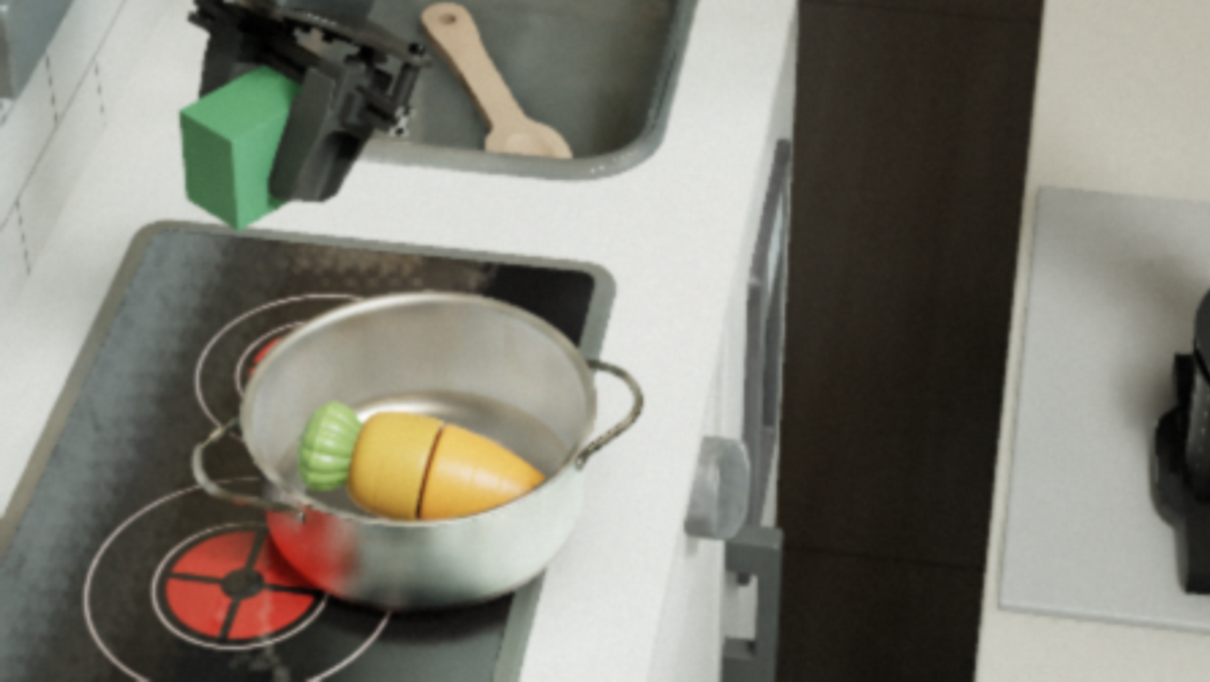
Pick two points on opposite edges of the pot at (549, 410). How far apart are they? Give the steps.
True span: about 12.6 cm
Edges: (267, 351), (569, 539)
Span in pixels = sqrt((569 - 267)^2 + (539 - 351)^2) = 356 px
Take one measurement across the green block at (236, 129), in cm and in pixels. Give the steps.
True span: about 4.9 cm
Edges: (226, 223), (243, 76)
Span in pixels = sqrt((243 - 226)^2 + (223 - 76)^2) = 148 px
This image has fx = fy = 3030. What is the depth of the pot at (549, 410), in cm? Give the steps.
Depth = focal length * true span / span in pixels = 3030 * 12.6 / 356 = 107.2 cm
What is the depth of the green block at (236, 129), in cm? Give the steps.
Depth = focal length * true span / span in pixels = 3030 * 4.9 / 148 = 100.3 cm
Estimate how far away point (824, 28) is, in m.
2.305
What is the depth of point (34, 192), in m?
1.175
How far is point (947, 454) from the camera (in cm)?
193.1
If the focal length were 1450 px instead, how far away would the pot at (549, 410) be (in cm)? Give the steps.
Depth = focal length * true span / span in pixels = 1450 * 12.6 / 356 = 51.3 cm
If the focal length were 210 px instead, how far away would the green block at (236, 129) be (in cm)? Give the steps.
Depth = focal length * true span / span in pixels = 210 * 4.9 / 148 = 7.0 cm
